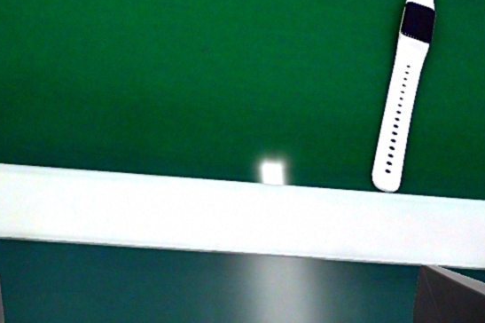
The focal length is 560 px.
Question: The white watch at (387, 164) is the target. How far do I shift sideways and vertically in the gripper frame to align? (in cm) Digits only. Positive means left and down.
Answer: (-12.4, 6.8)

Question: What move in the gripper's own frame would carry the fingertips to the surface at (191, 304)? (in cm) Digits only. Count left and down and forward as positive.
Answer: (0.1, 11.1, 14.4)

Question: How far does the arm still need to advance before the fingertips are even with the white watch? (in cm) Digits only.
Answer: 22.6

